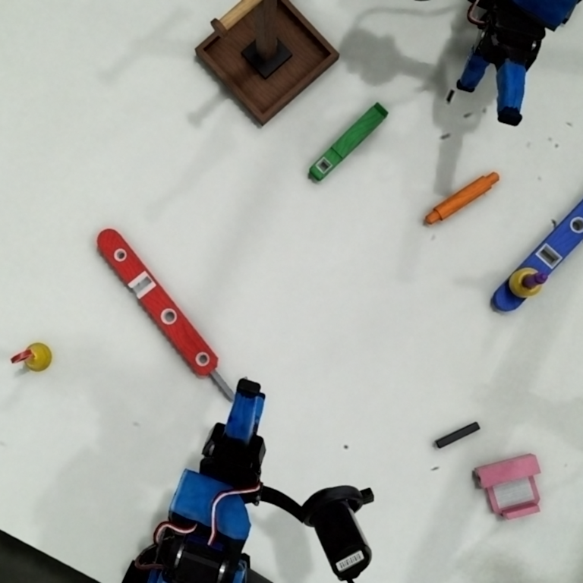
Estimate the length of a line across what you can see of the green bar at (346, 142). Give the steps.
True size ≈ 9.5 cm
Edge pixels: (312, 176), (384, 107)
Apparent size = √((384 - 312)² + (176 - 107)²) = 100 px
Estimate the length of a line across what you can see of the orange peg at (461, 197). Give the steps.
True size ≈ 8.1 cm
Edge pixels: (426, 221), (498, 174)
Apparent size = √((498 - 426)² + (221 - 174)²) = 86 px
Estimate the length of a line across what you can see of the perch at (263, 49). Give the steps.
True size ≈ 10.2 cm
Edge pixels: (225, 85), (302, 14)
Apparent size = √((302 - 225)² + (85 - 14)²) = 105 px
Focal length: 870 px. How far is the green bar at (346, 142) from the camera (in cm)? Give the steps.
Distance from the camera = focal length · true size / apparent size = 870 · 9.5 / 100 = 82.7 cm
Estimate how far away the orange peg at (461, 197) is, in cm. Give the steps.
Distance from the camera = focal length · true size / apparent size = 870 · 8.1 / 86 = 81.9 cm
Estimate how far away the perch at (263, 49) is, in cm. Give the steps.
Distance from the camera = focal length · true size / apparent size = 870 · 10.2 / 105 = 84.5 cm
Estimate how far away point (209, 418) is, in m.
0.837
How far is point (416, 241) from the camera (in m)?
0.837
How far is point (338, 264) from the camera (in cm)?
84.0
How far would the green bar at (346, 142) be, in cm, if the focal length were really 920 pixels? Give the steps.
Distance from the camera = focal length · true size / apparent size = 920 · 9.5 / 100 = 87.4 cm
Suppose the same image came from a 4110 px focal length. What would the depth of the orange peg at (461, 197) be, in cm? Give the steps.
Distance from the camera = focal length · true size / apparent size = 4110 · 8.1 / 86 = 387.1 cm
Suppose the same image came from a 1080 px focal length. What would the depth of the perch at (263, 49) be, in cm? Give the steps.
Distance from the camera = focal length · true size / apparent size = 1080 · 10.2 / 105 = 104.9 cm
